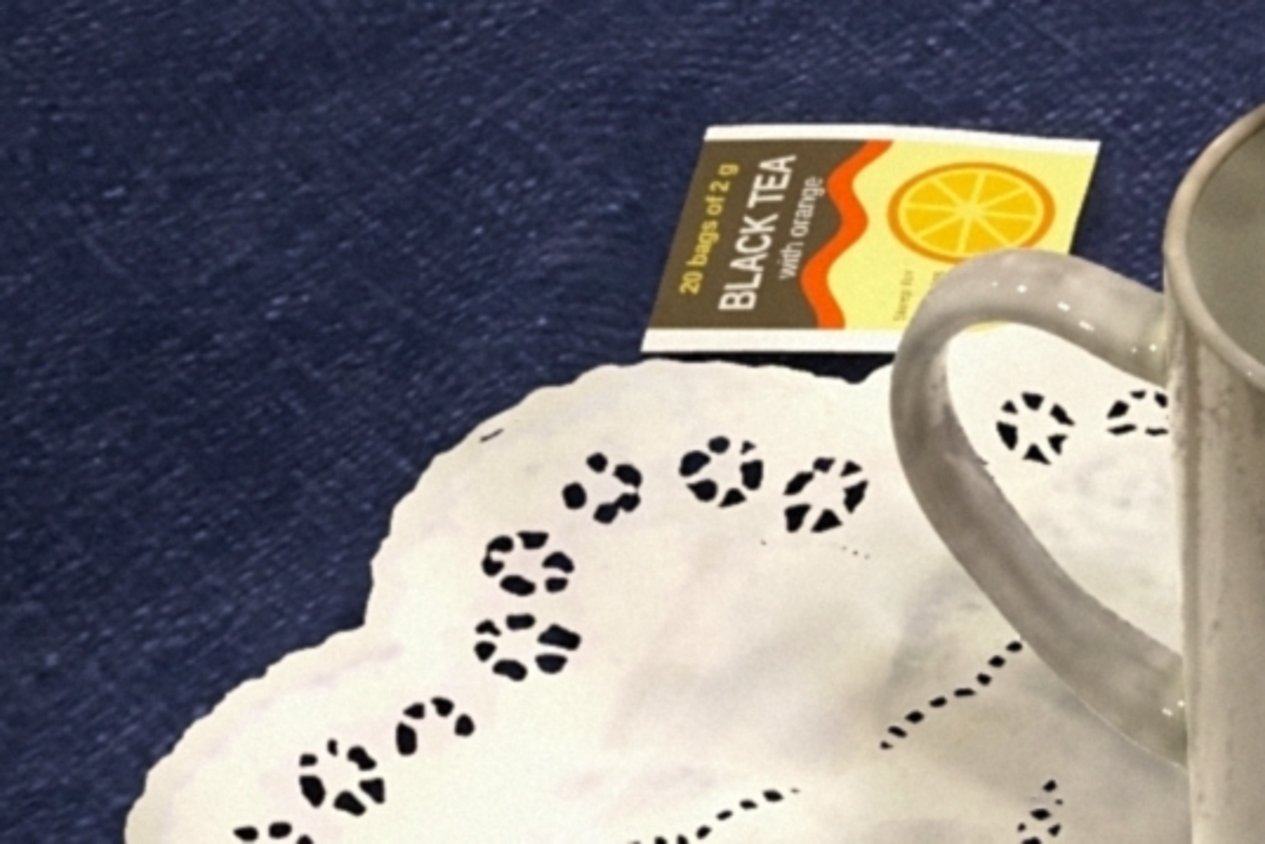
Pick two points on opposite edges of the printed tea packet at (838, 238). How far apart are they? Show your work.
Physical size: about 6.4 cm
Endpoints: (673, 238), (1071, 238)
Size in the image = 1071 - 673 = 398 px
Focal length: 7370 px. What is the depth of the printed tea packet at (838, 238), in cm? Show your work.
Distance from the camera = focal length * physical size / size in the image = 7370 * 6.4 / 398 = 118.5 cm
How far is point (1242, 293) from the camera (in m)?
1.00
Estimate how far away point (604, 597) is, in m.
1.10
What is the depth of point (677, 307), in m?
1.16
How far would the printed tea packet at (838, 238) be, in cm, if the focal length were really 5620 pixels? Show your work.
Distance from the camera = focal length * physical size / size in the image = 5620 * 6.4 / 398 = 90.4 cm
